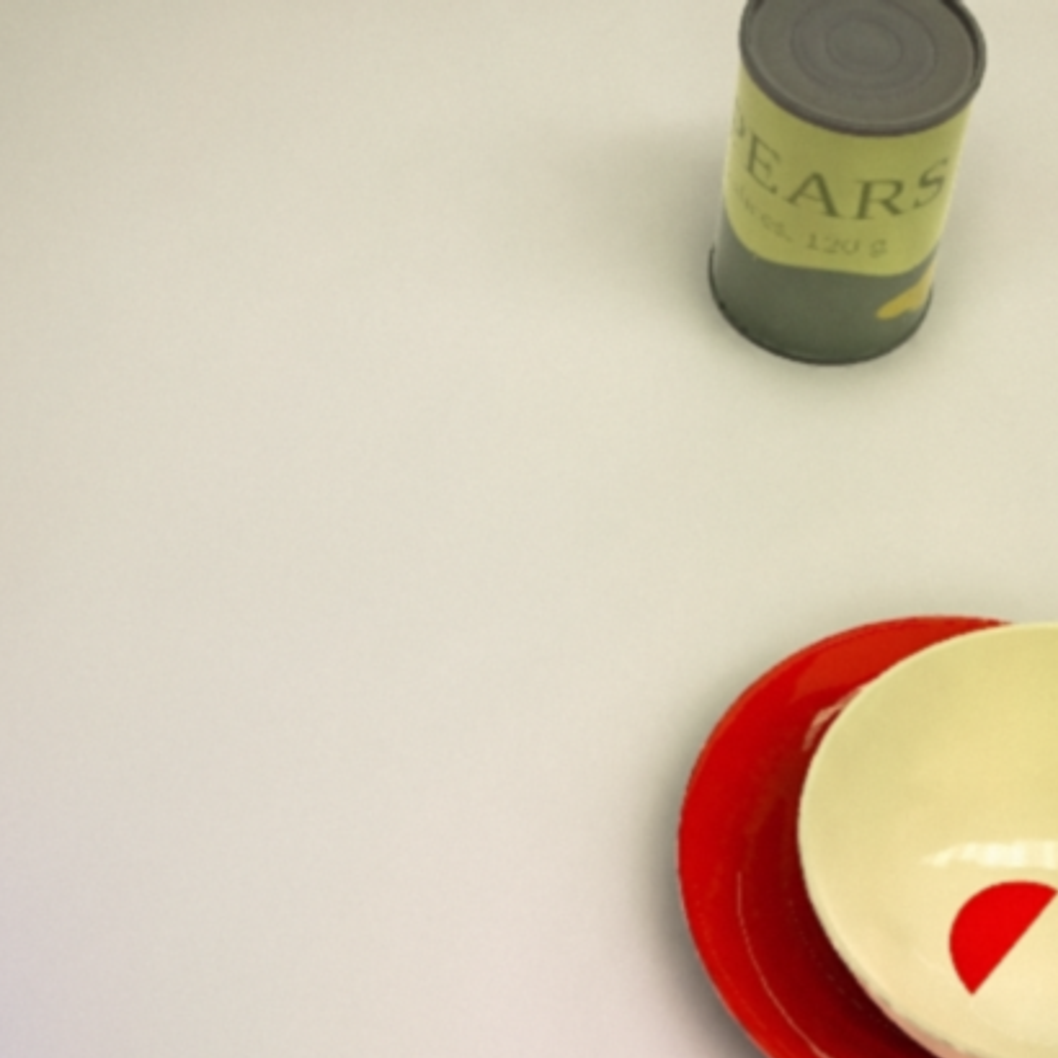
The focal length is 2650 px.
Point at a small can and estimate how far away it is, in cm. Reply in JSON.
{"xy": [868, 83], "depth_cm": 45.6}
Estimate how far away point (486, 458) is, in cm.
47.7
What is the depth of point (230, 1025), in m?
0.41
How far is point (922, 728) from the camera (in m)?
0.42
